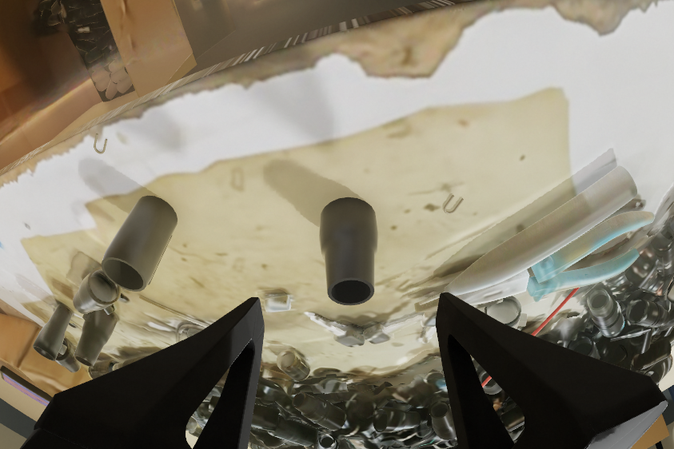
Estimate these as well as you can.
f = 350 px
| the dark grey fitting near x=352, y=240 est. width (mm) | 23 |
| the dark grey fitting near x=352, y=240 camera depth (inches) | 5.3 |
